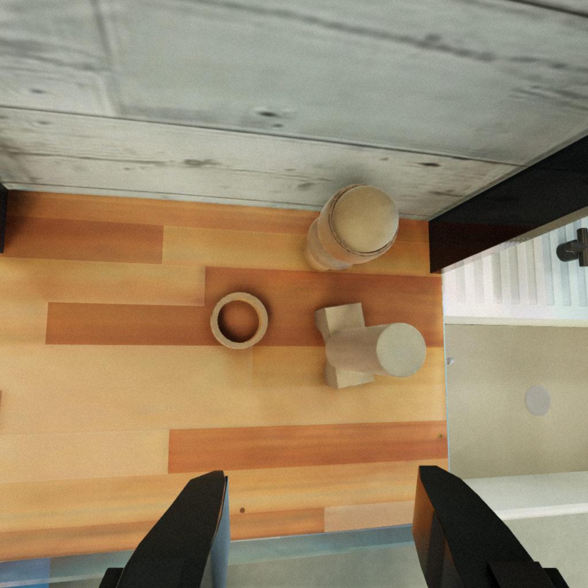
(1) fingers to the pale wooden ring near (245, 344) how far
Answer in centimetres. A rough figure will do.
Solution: 20
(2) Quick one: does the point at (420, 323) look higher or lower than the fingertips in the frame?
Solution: higher
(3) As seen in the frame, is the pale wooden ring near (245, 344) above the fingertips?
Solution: yes
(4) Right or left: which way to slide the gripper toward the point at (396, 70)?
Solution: right
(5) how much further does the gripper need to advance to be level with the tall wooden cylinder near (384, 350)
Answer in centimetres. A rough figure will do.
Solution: 11
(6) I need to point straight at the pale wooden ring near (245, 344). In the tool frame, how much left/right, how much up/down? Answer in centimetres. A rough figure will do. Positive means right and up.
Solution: [-4, -4]
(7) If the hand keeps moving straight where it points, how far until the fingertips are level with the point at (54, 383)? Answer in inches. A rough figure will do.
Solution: 7
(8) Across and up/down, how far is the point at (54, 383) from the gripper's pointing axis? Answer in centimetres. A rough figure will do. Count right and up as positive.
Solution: [-17, -5]
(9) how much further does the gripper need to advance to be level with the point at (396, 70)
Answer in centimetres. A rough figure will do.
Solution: 9
